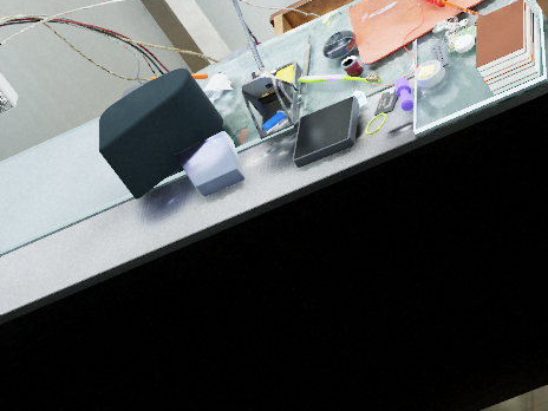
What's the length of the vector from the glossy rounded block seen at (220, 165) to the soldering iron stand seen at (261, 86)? roughly 0.16 metres
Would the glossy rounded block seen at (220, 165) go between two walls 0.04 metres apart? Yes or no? no
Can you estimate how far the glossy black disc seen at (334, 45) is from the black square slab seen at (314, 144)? 0.25 metres or so.
